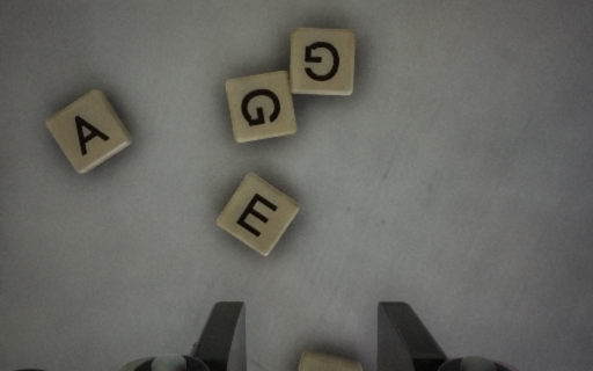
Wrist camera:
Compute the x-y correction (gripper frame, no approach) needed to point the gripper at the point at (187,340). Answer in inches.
Left by 1.5 in; down by 0.6 in.
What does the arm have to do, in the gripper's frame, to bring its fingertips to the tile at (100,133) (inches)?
Left by 2.5 in; up by 1.9 in; forward by 1.6 in.
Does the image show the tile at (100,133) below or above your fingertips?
Above.
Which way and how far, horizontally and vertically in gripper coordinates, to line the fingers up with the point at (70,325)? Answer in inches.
Left by 3.0 in; down by 0.5 in.
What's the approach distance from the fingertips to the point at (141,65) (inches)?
Approx. 1.7 in.
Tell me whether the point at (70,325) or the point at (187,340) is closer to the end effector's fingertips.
The point at (187,340).
